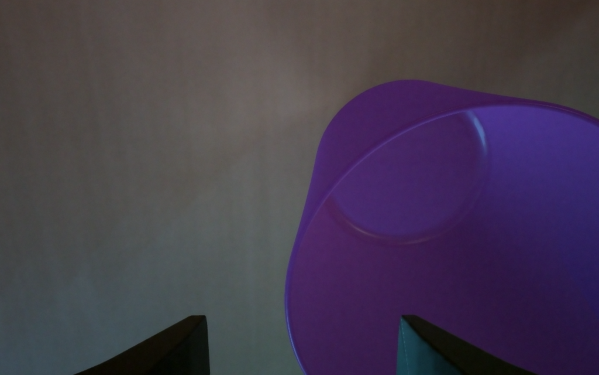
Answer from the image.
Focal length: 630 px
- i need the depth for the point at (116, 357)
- ~7.7 cm.
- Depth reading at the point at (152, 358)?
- ~7.6 cm.
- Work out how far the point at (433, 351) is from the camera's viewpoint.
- ~8.2 cm.
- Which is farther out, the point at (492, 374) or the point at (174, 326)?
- The point at (174, 326).
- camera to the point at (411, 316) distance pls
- ~10.4 cm.
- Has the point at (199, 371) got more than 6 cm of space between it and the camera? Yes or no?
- Yes.
